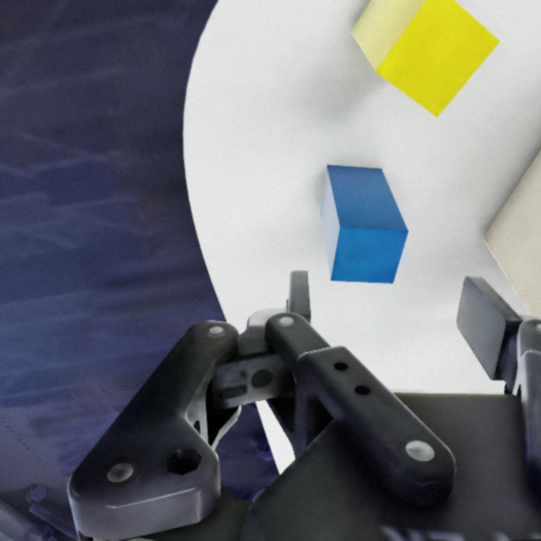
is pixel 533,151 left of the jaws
Nope
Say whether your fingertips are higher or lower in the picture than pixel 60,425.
Higher
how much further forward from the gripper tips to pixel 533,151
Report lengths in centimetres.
7.7 centimetres
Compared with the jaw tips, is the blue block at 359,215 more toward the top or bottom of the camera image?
Top
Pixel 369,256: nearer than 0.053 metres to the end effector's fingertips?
Yep
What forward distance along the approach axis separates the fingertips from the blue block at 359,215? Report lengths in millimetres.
28 millimetres
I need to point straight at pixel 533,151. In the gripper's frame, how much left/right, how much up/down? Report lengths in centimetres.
Right 8.9 centimetres, up 4.3 centimetres
